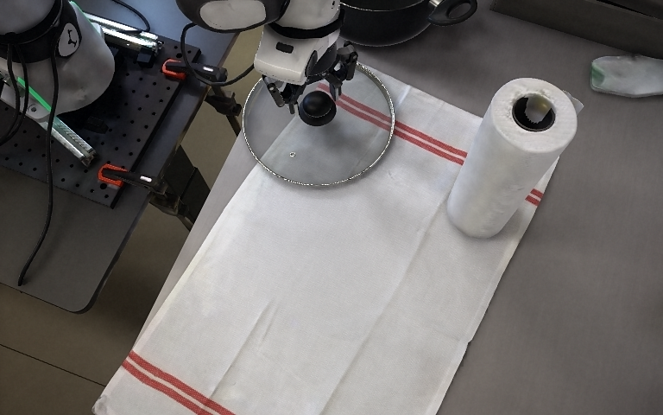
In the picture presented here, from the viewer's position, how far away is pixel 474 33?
3.183ft

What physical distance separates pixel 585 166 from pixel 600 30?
0.817 feet

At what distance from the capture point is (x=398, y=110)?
0.908m

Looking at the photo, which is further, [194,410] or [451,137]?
[451,137]

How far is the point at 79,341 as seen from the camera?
1.639 meters

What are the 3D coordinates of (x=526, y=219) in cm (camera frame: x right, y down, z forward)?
(29.4, 1.8, 83.2)

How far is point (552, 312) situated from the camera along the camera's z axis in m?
0.781

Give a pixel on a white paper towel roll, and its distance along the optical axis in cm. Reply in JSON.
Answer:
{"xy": [510, 124], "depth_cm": 57.4}

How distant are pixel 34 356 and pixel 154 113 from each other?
3.657 feet

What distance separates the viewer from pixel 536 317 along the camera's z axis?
778mm

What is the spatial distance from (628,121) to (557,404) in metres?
0.471

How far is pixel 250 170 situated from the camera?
874mm

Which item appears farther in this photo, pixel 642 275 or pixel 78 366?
pixel 78 366

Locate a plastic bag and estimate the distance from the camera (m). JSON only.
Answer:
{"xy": [615, 76], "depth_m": 0.917}

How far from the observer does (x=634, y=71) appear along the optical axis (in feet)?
3.020

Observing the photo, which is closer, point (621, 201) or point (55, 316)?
point (621, 201)

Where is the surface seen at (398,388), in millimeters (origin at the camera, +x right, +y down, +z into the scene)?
(90, 244, 742)

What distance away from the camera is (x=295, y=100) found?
80.7cm

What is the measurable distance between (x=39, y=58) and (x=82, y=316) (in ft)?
3.700
